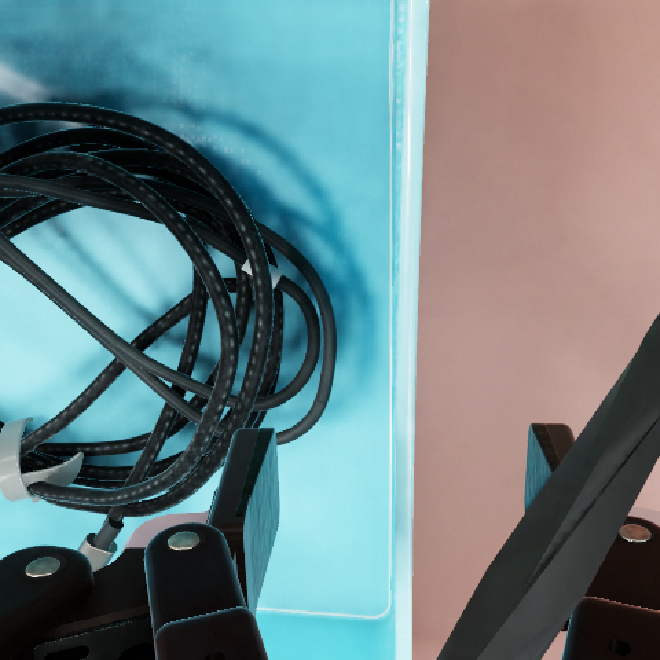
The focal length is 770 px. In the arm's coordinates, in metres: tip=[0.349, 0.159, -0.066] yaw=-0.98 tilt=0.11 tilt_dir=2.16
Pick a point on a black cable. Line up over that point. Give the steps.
Black cable: pixel (19, 187)
Spot straight below the gripper: (403, 455)
Gap right in the picture ~ -0.111 m
Gap up in the picture ~ 0.048 m
Picture right, in the arm's axes = (cos(yaw), sin(yaw)) = (cos(-0.98), sin(-0.98)) = (0.557, -0.830)
Picture up, in the arm's axes = (-sin(yaw), cos(yaw)) = (0.830, 0.557)
Move = gap right * picture right + gap up * picture up = -0.111 * (0.557, -0.830) + 0.048 * (0.830, 0.557) = (-0.022, 0.119) m
New position = tip + move = (0.349, 0.159) + (-0.022, 0.119) = (0.327, 0.278) m
Length of the move = sqrt((-0.022)**2 + 0.119**2) = 0.121 m
Lined up before the move (within 0.02 m)? 0.121 >= 0.02, so no
